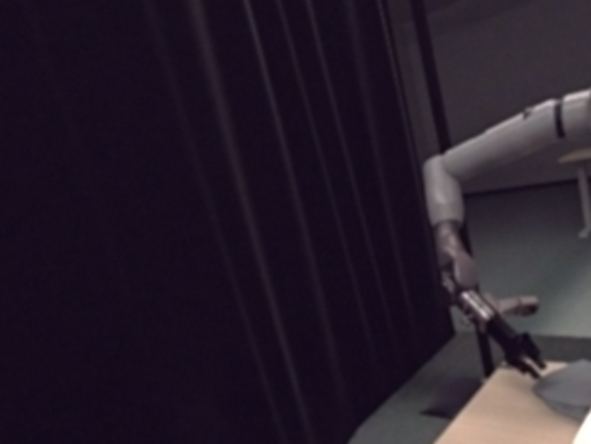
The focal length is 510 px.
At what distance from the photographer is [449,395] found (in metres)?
2.241

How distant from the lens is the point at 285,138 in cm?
207.8

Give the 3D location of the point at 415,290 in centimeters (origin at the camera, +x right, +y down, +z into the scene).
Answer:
(66.6, 37.4, 262.3)

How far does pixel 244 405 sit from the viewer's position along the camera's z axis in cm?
161.1

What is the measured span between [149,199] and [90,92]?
29.8 cm

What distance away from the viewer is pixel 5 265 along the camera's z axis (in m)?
1.185

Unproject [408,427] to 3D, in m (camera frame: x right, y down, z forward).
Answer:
(0.508, 0.898, 2.100)

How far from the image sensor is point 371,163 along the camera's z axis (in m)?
2.418

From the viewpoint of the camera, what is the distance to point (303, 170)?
2132 mm

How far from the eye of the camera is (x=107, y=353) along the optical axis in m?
1.304

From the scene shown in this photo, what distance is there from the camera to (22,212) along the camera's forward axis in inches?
47.99

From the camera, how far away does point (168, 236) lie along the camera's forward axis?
149.9 centimetres

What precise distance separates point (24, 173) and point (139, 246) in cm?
32.0

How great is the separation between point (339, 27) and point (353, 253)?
3.376 feet

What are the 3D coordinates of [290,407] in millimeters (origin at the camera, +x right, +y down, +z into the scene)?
(1, 664, 1787)
